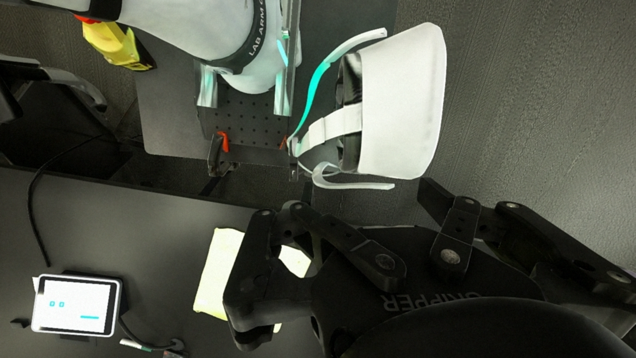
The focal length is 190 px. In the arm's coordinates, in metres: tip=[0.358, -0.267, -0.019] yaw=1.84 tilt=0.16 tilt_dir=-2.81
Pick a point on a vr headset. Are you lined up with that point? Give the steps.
Vr headset: pixel (381, 142)
Going straight down, the gripper lands at: (350, 165)
Gap right in the picture ≈ 0.031 m
Gap up in the picture ≈ 0.028 m
Picture right, in the arm's axes = (cos(yaw), sin(yaw)) = (cos(1.84), sin(1.84)) = (-0.266, 0.964)
Picture up, in the arm's axes = (-sin(yaw), cos(yaw)) = (-0.964, -0.266)
Move = gap right · picture right + gap up · picture up = 0.031 · (-0.266, 0.964) + 0.028 · (-0.964, -0.266) = (-0.035, 0.022) m
Target = tip + move = (0.358, -0.267) + (-0.035, 0.022) = (0.323, -0.245) m
Distance to move = √((-0.035)² + 0.022²) = 0.041 m
Lined up (within 0.02 m)? 0.041 ≥ 0.02, so no
